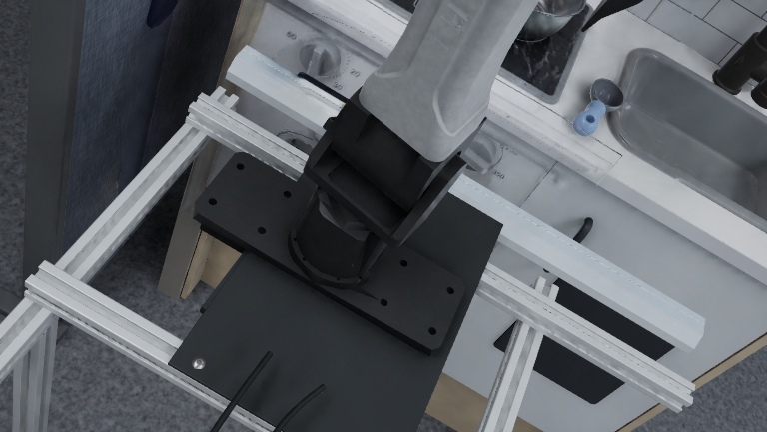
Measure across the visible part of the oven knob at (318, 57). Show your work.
Physical span ≈ 4.2 cm
Opposite edges: (299, 57), (340, 57)
Span in pixels = 340 − 299 = 41 px
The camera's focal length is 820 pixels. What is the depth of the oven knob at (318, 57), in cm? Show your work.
Depth = focal length × physical span / span in pixels = 820 × 4.2 / 41 = 84.0 cm
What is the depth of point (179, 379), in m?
0.528
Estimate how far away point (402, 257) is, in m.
0.611
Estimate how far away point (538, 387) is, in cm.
105.7
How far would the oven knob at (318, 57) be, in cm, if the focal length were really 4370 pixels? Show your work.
Depth = focal length × physical span / span in pixels = 4370 × 4.2 / 41 = 447.7 cm
